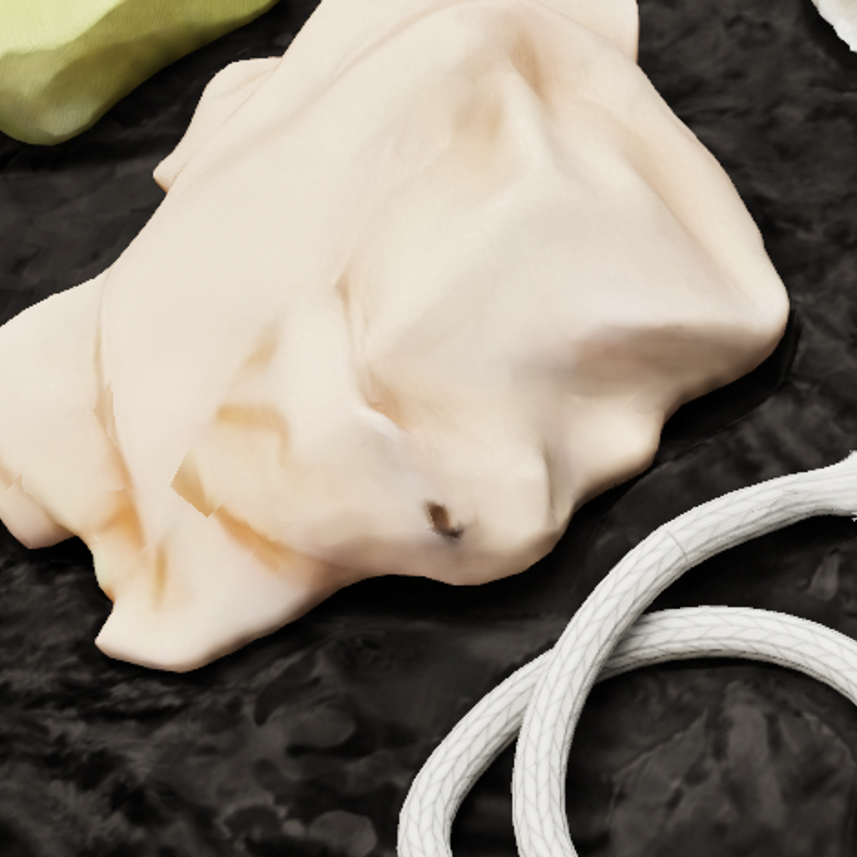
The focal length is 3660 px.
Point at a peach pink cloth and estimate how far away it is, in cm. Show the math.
Pixel: (372, 283)
Edge pixels: (36, 548), (675, 115)
Size in the image = √((675 - 36)² + (548 - 115)²) = 772 px
Actual size ≈ 21.2 cm
Depth = focal length · actual size / size in the image = 3660 · 21.2 / 772 = 100.5 cm
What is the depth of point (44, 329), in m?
1.004
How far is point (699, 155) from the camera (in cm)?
101.6
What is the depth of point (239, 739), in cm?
95.4
